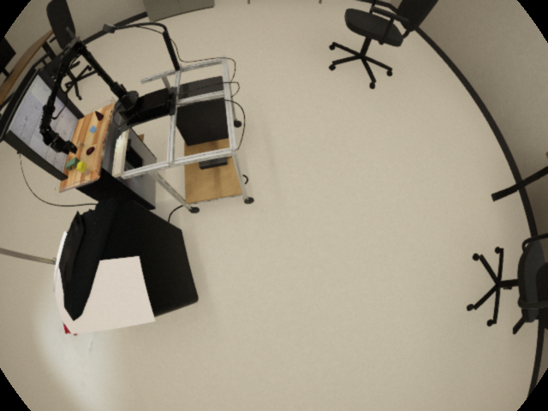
The distance separating the point at (x=71, y=315) and the black white box @ (x=134, y=278) is roughly 366 millimeters.
From the viewpoint of this photo, the black white box @ (x=134, y=278) is 571 millimeters away.
The camera sees the black jacket @ (x=83, y=250) at a depth of 556 millimeters.
In this image, the depth of the point at (x=91, y=266) is roughly 551 millimeters.
The camera sees the point at (x=189, y=297) at a depth of 894 millimeters.
